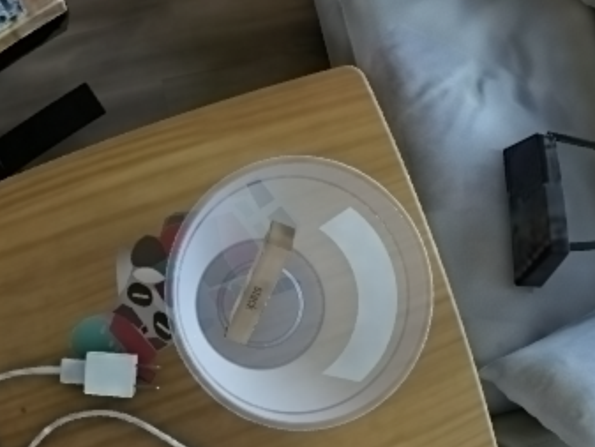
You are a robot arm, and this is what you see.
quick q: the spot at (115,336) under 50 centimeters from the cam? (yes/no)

Yes.

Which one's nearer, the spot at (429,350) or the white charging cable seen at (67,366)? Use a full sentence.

Checking the spot at (429,350) against the white charging cable seen at (67,366), the one with less depth is the white charging cable seen at (67,366).

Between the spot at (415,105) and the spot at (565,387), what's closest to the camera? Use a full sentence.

Between the spot at (415,105) and the spot at (565,387), the one more in the foreground is the spot at (565,387).

